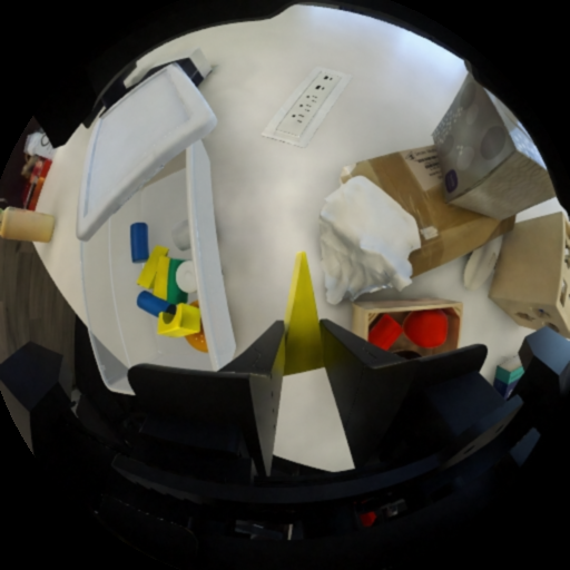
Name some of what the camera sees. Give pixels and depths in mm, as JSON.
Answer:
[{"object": "white lid", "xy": [167, 119], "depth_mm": 151}, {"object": "yellow block", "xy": [300, 308], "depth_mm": 97}, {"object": "blue block", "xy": [139, 245], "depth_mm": 260}, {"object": "cardboard box", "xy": [419, 170], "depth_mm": 192}, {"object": "white crumpled paper", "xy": [362, 226], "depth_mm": 198}]

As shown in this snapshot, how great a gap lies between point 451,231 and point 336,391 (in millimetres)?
233

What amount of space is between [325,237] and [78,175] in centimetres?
68.8

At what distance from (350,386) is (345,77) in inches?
18.26

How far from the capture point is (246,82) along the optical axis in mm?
261

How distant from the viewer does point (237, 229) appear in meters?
0.271

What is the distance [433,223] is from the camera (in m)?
0.191

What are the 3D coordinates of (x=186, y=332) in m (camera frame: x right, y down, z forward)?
(-0.119, 0.057, 0.230)

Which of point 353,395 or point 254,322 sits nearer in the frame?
point 353,395

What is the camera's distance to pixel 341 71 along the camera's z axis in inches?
9.45

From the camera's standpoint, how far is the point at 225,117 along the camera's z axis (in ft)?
0.880

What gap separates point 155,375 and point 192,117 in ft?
0.684

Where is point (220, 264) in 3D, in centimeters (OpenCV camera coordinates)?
(-8.7, -2.8, 27.6)

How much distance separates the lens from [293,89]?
25.3 centimetres

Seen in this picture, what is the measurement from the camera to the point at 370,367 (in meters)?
0.054

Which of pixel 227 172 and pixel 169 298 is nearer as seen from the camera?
pixel 169 298

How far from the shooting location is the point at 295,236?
263 mm
